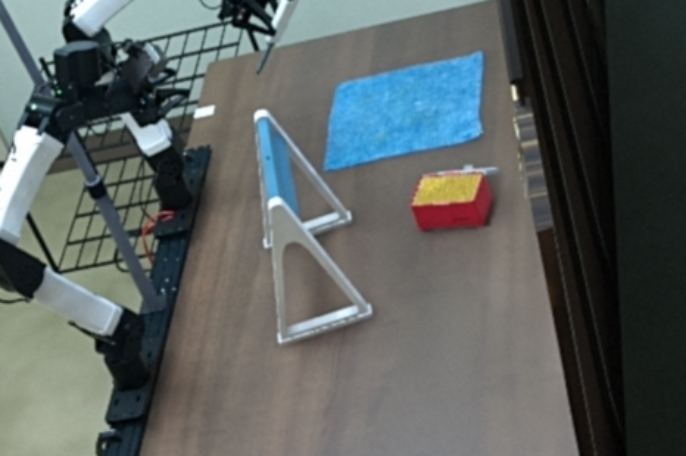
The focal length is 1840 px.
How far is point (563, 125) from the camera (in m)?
2.961
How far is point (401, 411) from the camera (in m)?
2.921
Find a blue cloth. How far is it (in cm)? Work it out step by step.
Location: (445, 115)
Edge pixels: (328, 128), (481, 95)
Span in the image = sqrt((481 - 328)**2 + (128 - 95)**2) = 157 px
Actual span ~ 30.9 cm
Depth = focal length * actual span / span in the image = 1840 * 30.9 / 157 = 362.1 cm
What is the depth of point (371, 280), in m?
3.210
